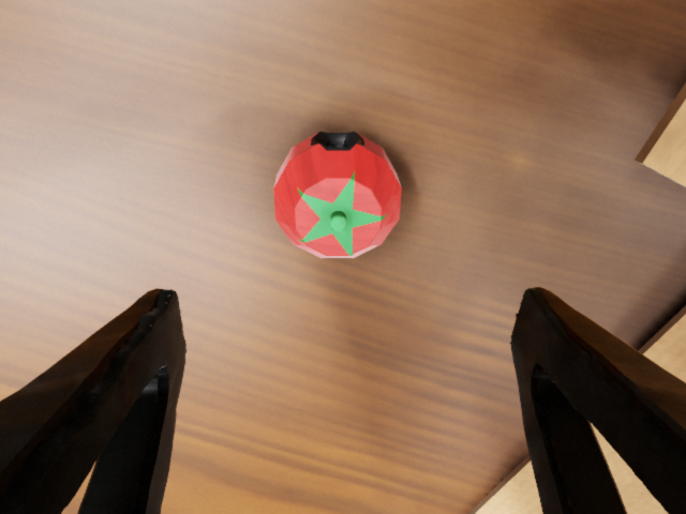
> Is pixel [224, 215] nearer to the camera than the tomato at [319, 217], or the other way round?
The tomato at [319, 217]
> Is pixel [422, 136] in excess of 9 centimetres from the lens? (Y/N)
Y
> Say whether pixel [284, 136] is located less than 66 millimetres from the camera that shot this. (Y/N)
N
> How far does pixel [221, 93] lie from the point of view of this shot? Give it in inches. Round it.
6 inches
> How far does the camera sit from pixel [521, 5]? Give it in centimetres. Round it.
14 centimetres
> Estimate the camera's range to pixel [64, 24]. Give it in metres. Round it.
0.14 metres
